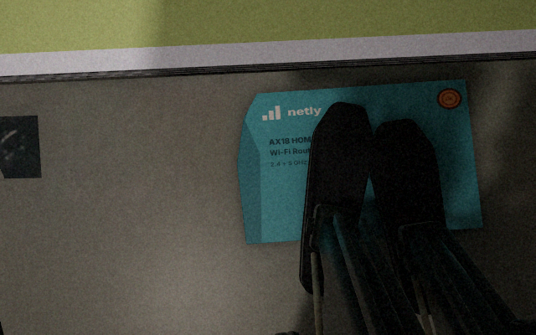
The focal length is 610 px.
The forward offset of the spot at (476,10) from the gripper's fingertips along the gripper's pointing direction is 9 centimetres.
The forward offset of the spot at (7,31) from the gripper's fingertips along the gripper's pointing direction is 8 centimetres.
The forward offset of the spot at (3,37) from the gripper's fingertips along the gripper's pointing direction is 8 centimetres.
